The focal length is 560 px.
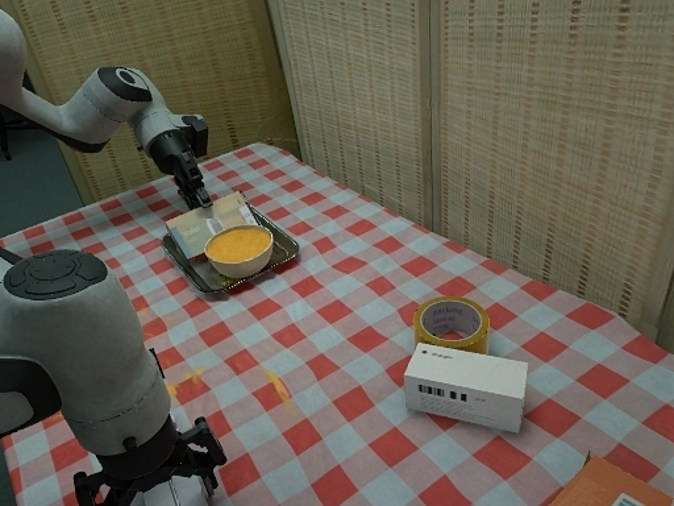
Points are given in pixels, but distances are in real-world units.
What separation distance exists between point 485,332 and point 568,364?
12.4 cm

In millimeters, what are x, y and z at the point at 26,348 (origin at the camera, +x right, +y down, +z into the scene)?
(-230, 71, 419)

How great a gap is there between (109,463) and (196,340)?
14.33 inches

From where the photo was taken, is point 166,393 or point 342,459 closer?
point 166,393

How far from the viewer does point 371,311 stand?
88.6cm

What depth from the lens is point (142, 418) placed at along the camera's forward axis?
0.493 m

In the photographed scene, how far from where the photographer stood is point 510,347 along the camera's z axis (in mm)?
793

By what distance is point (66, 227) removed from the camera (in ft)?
3.995

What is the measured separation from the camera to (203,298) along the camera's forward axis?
961mm

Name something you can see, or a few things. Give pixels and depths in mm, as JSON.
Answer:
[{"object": "small white box", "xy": [433, 381], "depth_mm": 679}]

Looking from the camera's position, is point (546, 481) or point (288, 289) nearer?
point (546, 481)

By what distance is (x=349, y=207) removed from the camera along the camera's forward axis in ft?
3.785

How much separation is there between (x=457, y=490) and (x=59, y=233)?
0.970 m

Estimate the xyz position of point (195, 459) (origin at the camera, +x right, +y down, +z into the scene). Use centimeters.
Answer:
(-15.5, 22.6, 61.9)

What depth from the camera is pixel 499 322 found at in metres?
0.836

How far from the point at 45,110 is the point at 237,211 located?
1.248ft

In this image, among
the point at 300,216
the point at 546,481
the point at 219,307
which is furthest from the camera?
the point at 300,216

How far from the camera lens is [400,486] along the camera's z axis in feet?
2.094
